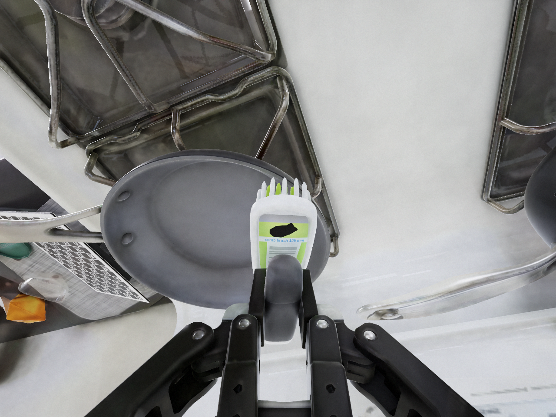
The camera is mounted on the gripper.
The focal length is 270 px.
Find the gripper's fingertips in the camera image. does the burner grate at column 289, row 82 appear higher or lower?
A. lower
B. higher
B
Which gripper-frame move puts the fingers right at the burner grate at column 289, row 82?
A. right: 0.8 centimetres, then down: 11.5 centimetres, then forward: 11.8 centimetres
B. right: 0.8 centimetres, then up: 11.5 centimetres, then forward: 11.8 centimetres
B
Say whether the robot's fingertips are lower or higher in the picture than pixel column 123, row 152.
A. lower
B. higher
A
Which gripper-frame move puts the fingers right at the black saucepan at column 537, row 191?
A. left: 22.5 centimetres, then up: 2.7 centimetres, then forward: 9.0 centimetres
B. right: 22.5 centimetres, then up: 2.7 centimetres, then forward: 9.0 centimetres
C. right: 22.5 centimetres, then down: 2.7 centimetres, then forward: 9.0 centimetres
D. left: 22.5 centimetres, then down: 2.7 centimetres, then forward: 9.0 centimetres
B
